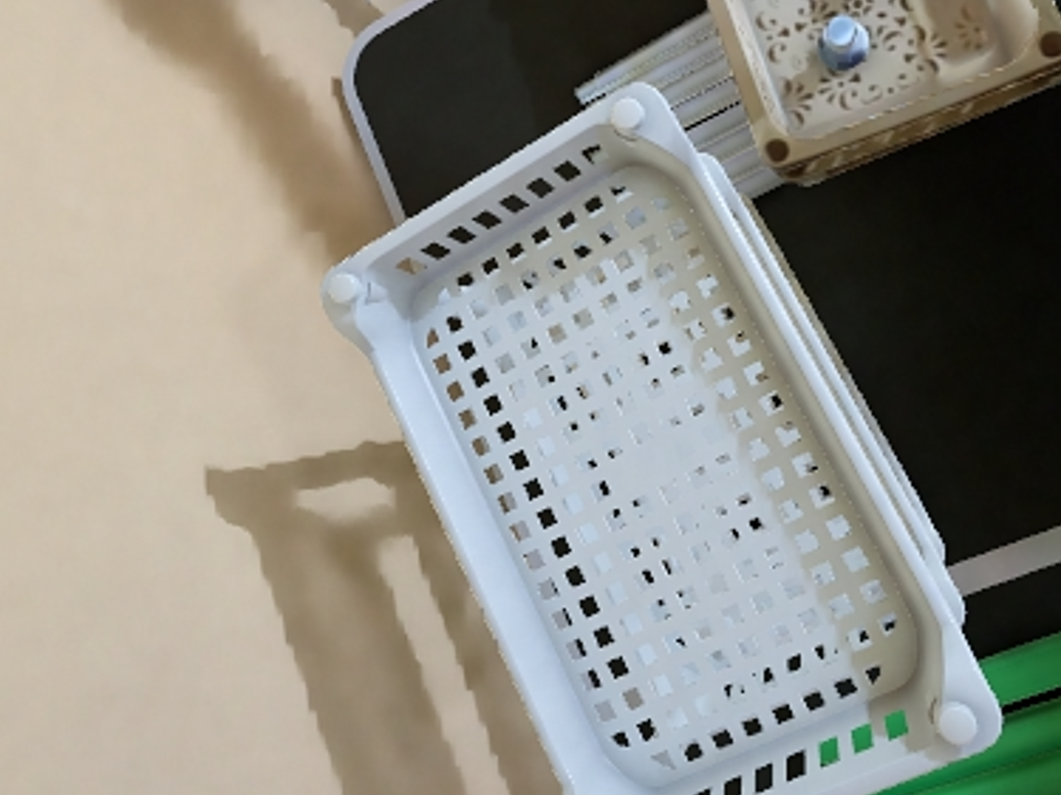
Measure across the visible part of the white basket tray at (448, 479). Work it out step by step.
Actual size ~ 17.4 cm
Opposite edges: (469, 585), (837, 401)
Apparent size = sqrt((837 - 469)**2 + (585 - 401)**2) = 411 px
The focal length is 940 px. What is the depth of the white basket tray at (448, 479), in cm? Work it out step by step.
Depth = focal length * actual size / apparent size = 940 * 17.4 / 411 = 39.8 cm
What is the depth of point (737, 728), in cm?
38.9
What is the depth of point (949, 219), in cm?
68.0
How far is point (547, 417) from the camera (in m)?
0.420
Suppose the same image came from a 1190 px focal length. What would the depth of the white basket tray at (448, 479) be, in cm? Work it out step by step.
Depth = focal length * actual size / apparent size = 1190 * 17.4 / 411 = 50.4 cm
